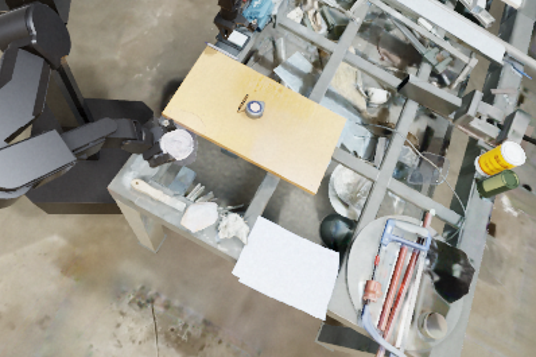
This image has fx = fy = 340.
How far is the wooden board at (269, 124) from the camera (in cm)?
120.2
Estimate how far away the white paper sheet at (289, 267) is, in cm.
108.2
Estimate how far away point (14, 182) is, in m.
0.641
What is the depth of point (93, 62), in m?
2.226
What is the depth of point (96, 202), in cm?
170.2
